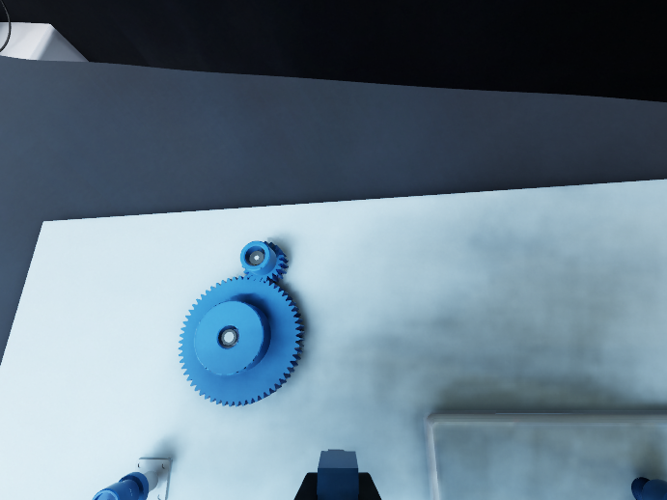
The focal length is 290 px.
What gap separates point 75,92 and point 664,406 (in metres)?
0.41

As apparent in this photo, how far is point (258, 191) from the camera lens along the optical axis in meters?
0.19

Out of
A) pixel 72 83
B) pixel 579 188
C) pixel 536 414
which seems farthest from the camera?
pixel 72 83

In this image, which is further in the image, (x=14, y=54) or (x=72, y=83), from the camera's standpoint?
(x=14, y=54)

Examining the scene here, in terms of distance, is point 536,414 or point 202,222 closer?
point 536,414

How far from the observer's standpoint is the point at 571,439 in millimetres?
109

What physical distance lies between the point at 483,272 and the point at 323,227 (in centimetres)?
8.8

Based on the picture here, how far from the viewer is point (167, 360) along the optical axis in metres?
0.15

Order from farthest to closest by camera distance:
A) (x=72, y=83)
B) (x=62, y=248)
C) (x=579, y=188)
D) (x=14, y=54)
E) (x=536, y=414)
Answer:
(x=14, y=54), (x=72, y=83), (x=62, y=248), (x=579, y=188), (x=536, y=414)

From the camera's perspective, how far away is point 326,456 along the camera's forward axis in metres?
0.09

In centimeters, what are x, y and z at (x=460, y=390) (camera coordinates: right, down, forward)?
(6.0, 6.6, 13.2)

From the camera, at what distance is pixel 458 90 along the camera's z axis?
0.19 metres

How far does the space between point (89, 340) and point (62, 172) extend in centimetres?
13.0

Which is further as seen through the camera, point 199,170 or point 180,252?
point 199,170

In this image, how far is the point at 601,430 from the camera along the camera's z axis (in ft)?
0.36

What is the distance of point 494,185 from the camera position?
16.8 centimetres

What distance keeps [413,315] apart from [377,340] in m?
0.02

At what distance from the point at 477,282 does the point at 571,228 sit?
58mm

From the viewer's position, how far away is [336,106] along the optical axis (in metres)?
0.20

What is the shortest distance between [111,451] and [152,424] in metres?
0.02

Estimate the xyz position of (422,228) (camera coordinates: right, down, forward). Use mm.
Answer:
(49, -12, 159)

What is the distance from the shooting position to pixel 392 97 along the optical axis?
0.20m

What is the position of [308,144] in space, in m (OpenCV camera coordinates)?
(-0.016, -0.069, 0.194)
